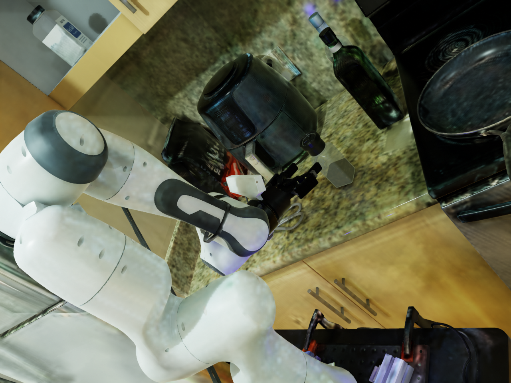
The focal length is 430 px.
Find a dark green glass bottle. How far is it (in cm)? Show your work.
Pixel: (345, 68)
Endpoints: (349, 93), (378, 71)
Apparent size = sqrt((378 - 349)**2 + (93 - 71)**2) = 36 px
True size ~ 9.4 cm
Depth = focal length * true size / apparent size = 430 * 9.4 / 36 = 112.3 cm
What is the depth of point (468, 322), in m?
1.303
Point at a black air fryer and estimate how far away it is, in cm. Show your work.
Pixel: (237, 98)
Endpoints: (215, 73), (301, 158)
Apparent size = sqrt((301 - 215)**2 + (158 - 73)**2) = 121 px
True size ~ 37.2 cm
Depth = focal length * true size / apparent size = 430 * 37.2 / 121 = 132.2 cm
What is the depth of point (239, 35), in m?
1.344
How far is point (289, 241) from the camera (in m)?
1.142
